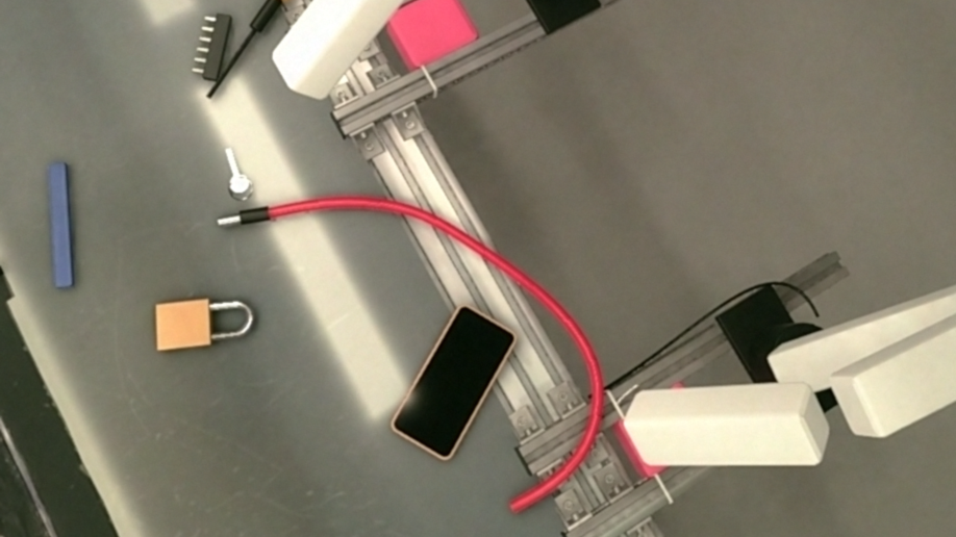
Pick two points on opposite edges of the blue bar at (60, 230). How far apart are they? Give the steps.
Physical span ≈ 13.0 cm
Opposite edges: (57, 162), (64, 288)
Span in the image = √((64 - 57)² + (288 - 162)²) = 126 px
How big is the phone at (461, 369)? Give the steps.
Physical span ≈ 14.8 cm
Opposite edges: (417, 445), (491, 318)
Span in the image = √((491 - 417)² + (445 - 318)²) = 147 px
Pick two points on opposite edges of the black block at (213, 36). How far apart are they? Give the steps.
Physical span ≈ 7.6 cm
Opposite edges: (204, 79), (219, 13)
Span in the image = √((219 - 204)² + (79 - 13)²) = 68 px
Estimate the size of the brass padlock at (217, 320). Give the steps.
Physical span ≈ 9.5 cm
Opposite edges: (156, 327), (253, 317)
Span in the image = √((253 - 156)² + (327 - 317)²) = 98 px
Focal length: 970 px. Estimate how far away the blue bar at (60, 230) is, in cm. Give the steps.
Depth = focal length · physical span / span in the image = 970 · 13.0 / 126 = 100.1 cm
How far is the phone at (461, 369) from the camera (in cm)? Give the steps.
Depth = focal length · physical span / span in the image = 970 · 14.8 / 147 = 97.7 cm
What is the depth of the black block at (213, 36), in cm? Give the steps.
Depth = focal length · physical span / span in the image = 970 · 7.6 / 68 = 108.4 cm
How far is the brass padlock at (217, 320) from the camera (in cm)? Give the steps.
Depth = focal length · physical span / span in the image = 970 · 9.5 / 98 = 94.0 cm
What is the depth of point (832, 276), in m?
1.075
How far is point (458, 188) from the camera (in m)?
1.075
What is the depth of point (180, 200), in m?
1.022
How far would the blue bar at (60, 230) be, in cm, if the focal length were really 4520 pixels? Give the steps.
Depth = focal length · physical span / span in the image = 4520 · 13.0 / 126 = 466.3 cm
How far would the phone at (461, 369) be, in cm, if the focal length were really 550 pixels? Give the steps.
Depth = focal length · physical span / span in the image = 550 · 14.8 / 147 = 55.4 cm
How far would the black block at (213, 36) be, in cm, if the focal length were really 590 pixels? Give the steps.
Depth = focal length · physical span / span in the image = 590 · 7.6 / 68 = 65.9 cm
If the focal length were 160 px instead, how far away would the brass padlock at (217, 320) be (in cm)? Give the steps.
Depth = focal length · physical span / span in the image = 160 · 9.5 / 98 = 15.5 cm
